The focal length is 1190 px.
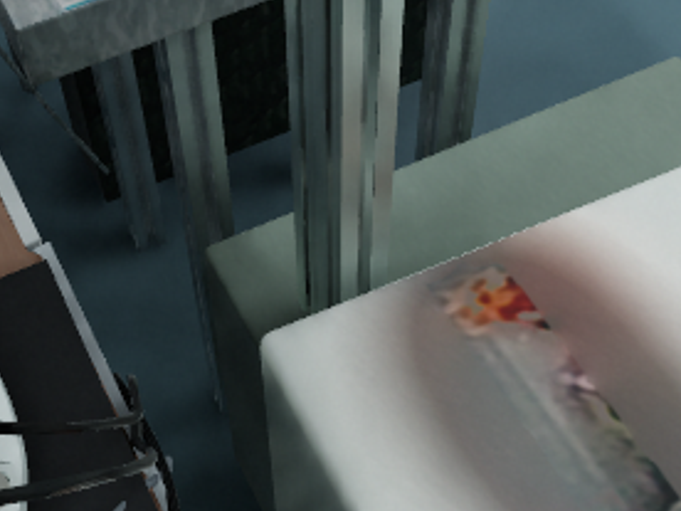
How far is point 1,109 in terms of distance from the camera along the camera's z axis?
5.563 ft

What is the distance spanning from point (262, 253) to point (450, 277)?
0.227 metres

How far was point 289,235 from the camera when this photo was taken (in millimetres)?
1054

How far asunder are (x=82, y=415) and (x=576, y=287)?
16.96 inches

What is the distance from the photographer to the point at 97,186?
161.2cm

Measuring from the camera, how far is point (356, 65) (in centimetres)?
69.6

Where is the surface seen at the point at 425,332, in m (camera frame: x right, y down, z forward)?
(0.058, 0.053, 0.843)

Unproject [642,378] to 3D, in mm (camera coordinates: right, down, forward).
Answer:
(200, 82, 823)

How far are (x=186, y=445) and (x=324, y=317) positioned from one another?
59.0cm

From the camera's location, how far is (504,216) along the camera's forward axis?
1067mm

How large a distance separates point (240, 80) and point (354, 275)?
72.3cm

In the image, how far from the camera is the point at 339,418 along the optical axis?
80.2cm

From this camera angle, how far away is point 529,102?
1.701 metres

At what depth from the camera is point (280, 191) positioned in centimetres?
160.7

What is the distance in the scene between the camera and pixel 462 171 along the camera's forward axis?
3.597 feet

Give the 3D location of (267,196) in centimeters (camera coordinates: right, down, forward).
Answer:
(-9.8, -8.0, 160.2)
